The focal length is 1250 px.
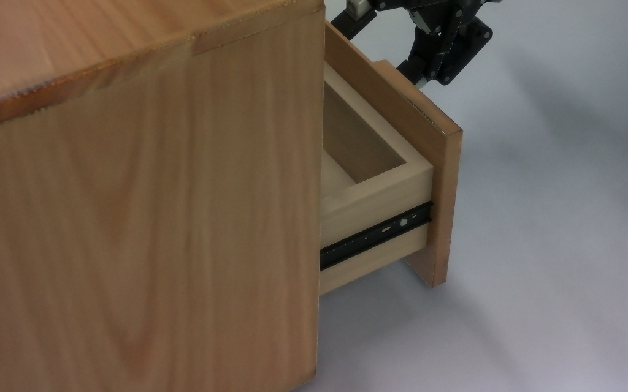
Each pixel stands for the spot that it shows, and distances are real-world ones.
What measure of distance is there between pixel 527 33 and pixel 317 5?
566mm

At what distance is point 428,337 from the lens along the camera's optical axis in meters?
0.911

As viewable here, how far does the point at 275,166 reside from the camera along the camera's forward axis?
0.716 metres

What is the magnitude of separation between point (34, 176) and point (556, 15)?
2.337 feet

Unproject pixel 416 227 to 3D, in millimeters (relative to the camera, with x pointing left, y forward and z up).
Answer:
(-71, 873, -22)

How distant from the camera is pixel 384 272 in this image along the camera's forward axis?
95.6 centimetres

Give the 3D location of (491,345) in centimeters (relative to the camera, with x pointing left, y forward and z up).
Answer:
(-12.9, 90.6, -10.9)

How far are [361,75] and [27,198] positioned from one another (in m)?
0.328

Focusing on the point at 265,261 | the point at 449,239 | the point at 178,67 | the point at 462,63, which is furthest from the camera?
the point at 462,63

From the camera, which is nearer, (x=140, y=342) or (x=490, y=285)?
(x=140, y=342)

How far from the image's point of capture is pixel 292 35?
659 mm

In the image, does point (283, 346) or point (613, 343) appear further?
point (613, 343)

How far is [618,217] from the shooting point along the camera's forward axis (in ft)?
3.293

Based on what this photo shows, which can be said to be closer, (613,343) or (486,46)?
(613,343)

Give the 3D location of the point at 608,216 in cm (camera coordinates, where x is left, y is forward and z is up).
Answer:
(-23.7, 100.4, -1.7)

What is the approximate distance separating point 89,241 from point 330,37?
1.003 feet

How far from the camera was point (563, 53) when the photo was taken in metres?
1.160

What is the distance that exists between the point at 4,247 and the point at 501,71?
615mm

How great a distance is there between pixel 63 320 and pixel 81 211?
77mm

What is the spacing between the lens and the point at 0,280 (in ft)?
2.136

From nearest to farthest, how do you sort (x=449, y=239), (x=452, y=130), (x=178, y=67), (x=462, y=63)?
(x=178, y=67) → (x=452, y=130) → (x=449, y=239) → (x=462, y=63)

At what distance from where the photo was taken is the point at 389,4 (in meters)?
0.916

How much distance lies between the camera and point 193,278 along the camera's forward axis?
73.7 cm
